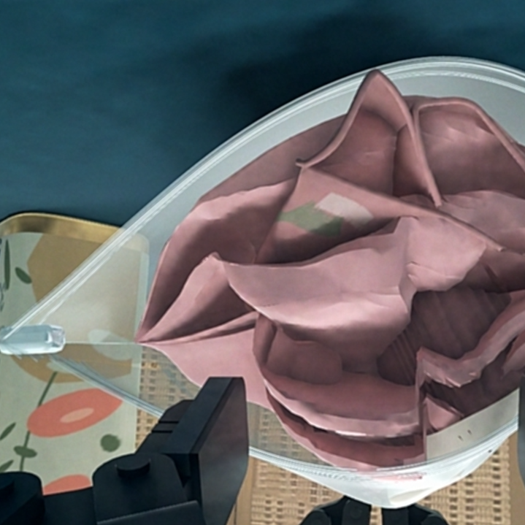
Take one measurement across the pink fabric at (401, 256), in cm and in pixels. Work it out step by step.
Actual span ≈ 8.7 cm
Edge pixels: (284, 429), (494, 119)
Span in pixels = sqrt((494 - 284)^2 + (429 - 119)^2) = 374 px
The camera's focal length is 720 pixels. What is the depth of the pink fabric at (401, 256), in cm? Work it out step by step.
Distance from the camera = focal length * actual span / span in pixels = 720 * 8.7 / 374 = 16.7 cm
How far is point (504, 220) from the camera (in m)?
0.165
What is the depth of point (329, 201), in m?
0.147
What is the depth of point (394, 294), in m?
0.154
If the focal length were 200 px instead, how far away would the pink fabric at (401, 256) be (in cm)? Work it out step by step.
Distance from the camera = focal length * actual span / span in pixels = 200 * 8.7 / 374 = 4.7 cm
